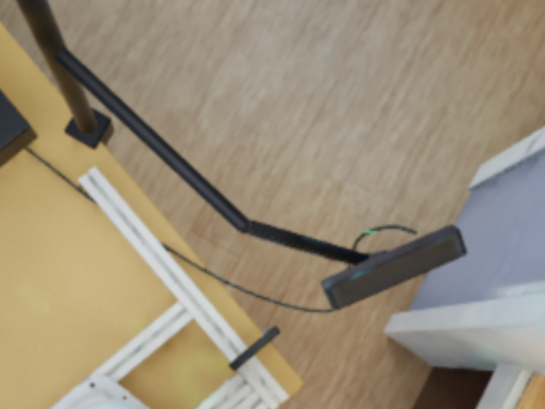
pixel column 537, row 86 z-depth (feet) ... 8.3
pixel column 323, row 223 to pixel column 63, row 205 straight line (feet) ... 3.0
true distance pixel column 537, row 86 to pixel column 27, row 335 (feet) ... 4.9
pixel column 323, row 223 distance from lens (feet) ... 7.9
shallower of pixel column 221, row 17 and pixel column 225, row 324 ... pixel column 225, row 324
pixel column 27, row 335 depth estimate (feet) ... 5.3
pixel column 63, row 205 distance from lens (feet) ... 5.4
